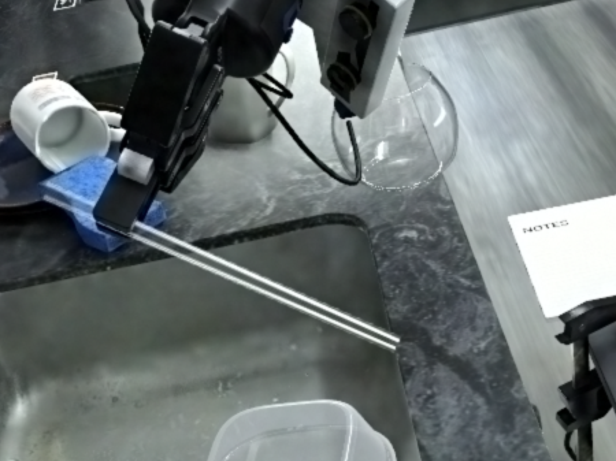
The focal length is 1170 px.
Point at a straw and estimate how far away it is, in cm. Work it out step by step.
Location: (378, 334)
Endpoints: (42, 188), (397, 344)
Size in the image = √((397 - 42)² + (344 - 188)²) = 388 px
True size ≈ 20.5 cm
Distance from the camera = focal length × true size / size in the image = 1170 × 20.5 / 388 = 61.8 cm
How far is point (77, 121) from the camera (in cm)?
131.6
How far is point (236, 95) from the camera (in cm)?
123.7
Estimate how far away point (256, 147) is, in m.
1.268
